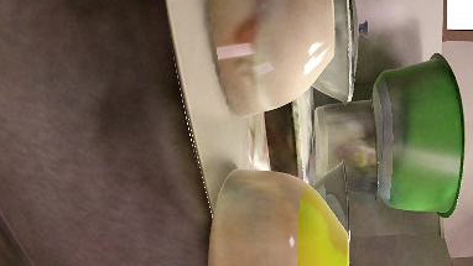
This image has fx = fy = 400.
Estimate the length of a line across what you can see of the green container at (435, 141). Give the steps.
Actual size ≈ 29.6 cm
Edges: (416, 63), (424, 211)
Size in pixels = √((424 − 416)² + (211 − 63)²) = 148 px
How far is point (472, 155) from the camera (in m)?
1.943
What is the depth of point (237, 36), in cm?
20.5
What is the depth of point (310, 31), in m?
0.220
